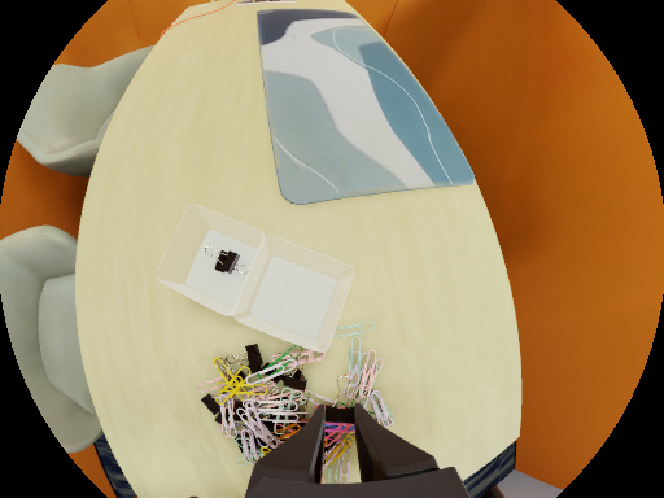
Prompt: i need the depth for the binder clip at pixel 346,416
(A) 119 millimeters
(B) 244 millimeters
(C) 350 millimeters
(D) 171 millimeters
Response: A

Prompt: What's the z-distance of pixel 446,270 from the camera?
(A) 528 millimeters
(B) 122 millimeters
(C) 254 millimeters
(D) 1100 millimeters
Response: C

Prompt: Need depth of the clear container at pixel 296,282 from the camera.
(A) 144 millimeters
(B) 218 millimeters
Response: B

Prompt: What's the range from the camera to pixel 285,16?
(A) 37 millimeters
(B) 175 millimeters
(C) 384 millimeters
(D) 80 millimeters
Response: C

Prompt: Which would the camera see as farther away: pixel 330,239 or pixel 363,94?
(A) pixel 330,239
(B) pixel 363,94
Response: B

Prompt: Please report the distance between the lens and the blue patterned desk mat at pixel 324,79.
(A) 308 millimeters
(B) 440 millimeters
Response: A

